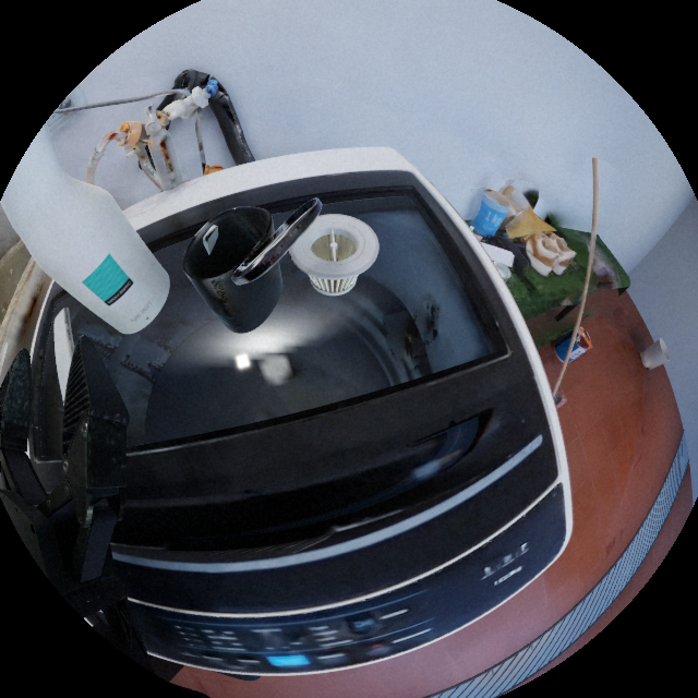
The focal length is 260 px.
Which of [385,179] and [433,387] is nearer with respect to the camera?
[433,387]

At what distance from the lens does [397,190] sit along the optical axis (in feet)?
0.858

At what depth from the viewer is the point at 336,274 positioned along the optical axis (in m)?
0.160

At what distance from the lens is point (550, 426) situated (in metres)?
0.170

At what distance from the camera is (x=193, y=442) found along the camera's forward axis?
0.156 meters

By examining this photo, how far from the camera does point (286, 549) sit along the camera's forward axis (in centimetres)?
14.6

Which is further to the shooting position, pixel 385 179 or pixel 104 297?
pixel 385 179

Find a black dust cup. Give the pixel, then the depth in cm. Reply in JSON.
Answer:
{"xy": [230, 254], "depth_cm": 17.5}

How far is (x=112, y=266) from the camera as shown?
12.5 cm

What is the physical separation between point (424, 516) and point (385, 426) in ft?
0.230

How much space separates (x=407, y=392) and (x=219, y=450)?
134 millimetres

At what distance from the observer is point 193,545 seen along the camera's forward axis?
0.149m

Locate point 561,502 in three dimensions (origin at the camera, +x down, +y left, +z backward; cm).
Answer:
(13.8, -19.1, -15.0)

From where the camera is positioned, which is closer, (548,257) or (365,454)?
(365,454)

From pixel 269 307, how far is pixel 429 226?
0.181 meters

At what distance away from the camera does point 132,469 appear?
0.137m

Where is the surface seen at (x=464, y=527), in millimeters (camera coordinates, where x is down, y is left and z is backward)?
(128, -83, -144)

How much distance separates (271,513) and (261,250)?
0.581ft
